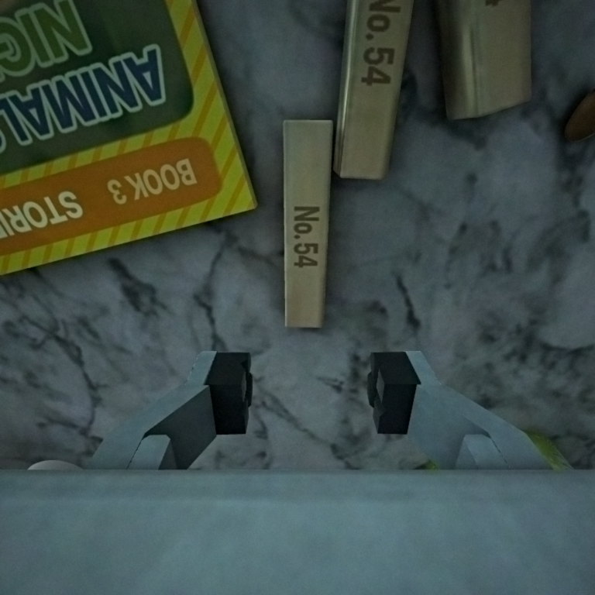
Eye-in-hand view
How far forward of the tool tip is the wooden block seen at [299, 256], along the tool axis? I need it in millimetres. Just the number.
29
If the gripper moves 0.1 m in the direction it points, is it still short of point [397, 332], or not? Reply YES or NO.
NO
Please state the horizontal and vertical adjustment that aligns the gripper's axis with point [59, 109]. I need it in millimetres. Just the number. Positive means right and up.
(-85, 74)
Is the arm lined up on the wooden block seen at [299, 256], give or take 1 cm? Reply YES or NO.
NO
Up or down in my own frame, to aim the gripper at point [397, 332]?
down
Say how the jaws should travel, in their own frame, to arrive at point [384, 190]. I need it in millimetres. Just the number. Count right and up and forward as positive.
(31, 46, 55)
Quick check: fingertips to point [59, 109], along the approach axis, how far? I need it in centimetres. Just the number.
4.5
